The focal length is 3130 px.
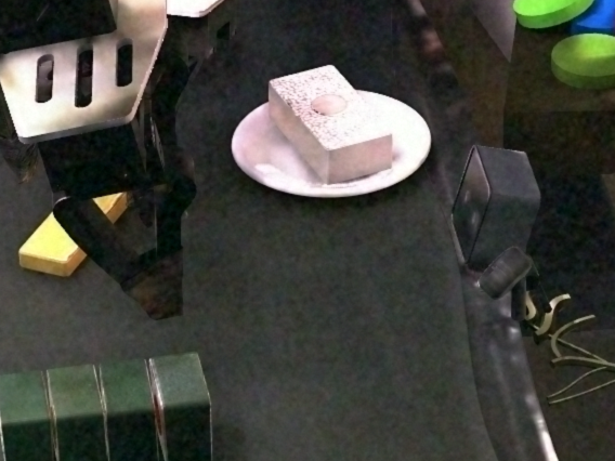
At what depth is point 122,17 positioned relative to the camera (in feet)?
3.860

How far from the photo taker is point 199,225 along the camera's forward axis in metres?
1.525

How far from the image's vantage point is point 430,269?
1489 mm

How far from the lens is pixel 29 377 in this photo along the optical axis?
136.4 cm

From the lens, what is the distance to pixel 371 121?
60.84 inches

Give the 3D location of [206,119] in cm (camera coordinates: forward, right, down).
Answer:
(160.6, -5.2, -5.7)

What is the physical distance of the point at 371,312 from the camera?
146.2 centimetres

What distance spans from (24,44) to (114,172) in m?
0.061

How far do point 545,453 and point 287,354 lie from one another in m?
0.136

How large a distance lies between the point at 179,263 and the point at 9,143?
0.328 meters

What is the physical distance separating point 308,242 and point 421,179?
0.078m

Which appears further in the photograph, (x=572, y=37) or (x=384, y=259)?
(x=572, y=37)

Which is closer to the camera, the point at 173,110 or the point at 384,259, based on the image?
the point at 173,110

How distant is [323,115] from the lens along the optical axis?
1.550m

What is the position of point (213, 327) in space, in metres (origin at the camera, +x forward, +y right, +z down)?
(1.455, -0.044, 0.045)

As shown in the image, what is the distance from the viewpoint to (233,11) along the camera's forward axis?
1.445 meters

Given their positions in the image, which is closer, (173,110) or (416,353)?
(173,110)

